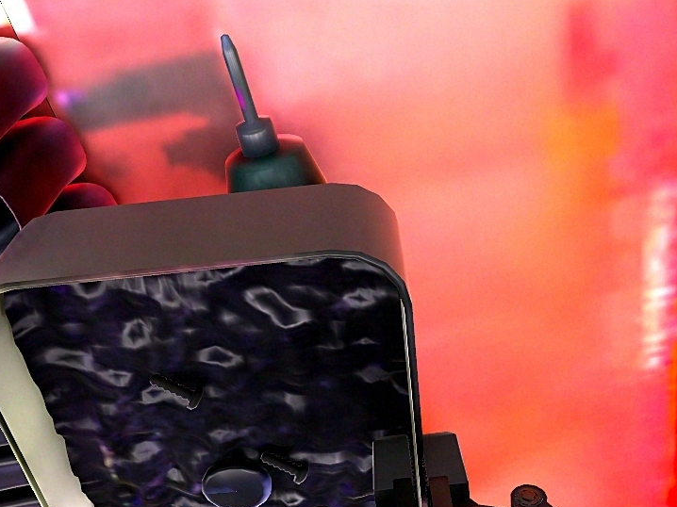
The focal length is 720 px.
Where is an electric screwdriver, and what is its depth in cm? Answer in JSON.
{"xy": [256, 157], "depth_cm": 21.8}
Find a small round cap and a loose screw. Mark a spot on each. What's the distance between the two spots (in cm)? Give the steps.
Small round cap: at (234, 487), depth ≈ 18.0 cm
Loose screw: at (298, 472), depth ≈ 17.8 cm
Difference in the image plane ≈ 1.7 cm
Depth difference = 18.0 − 17.8 = 0.2 cm
Distance = √(difference in the image plane² + depth difference²) = √(1.7² + 0.2²) = 1.7 cm
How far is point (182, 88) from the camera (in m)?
0.238
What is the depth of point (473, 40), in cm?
23.4
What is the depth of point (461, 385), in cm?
31.6
